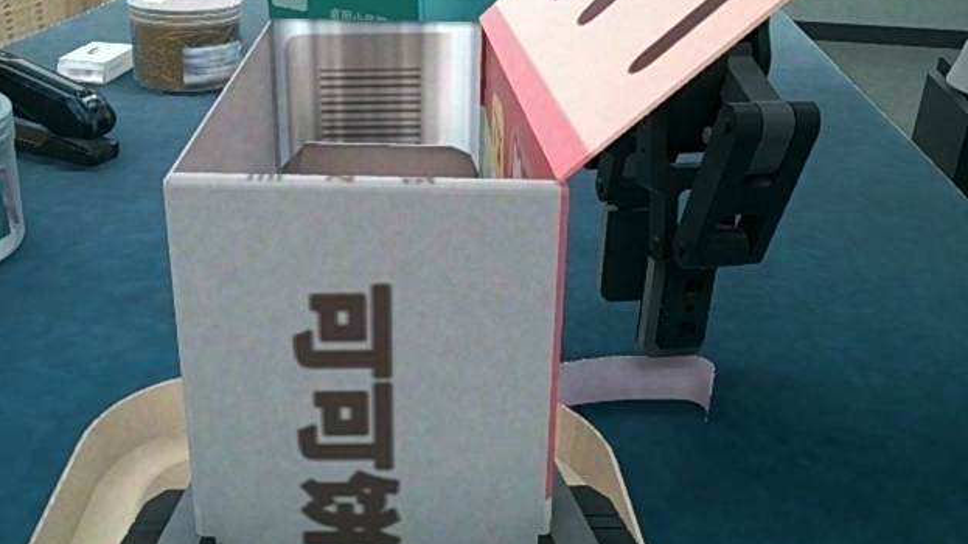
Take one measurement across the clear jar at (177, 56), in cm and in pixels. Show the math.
Actual size ~ 8.1 cm
Opposite edges: (132, 57), (242, 55)
Apparent size = sqrt((242 - 132)**2 + (57 - 55)**2) = 110 px
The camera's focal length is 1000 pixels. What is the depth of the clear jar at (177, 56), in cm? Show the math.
Distance = focal length * actual size / apparent size = 1000 * 8.1 / 110 = 73.6 cm
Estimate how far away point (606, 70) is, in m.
0.118
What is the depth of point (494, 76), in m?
0.182
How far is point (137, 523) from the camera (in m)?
0.135
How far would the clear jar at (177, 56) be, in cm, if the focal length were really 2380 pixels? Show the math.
Distance = focal length * actual size / apparent size = 2380 * 8.1 / 110 = 175.3 cm
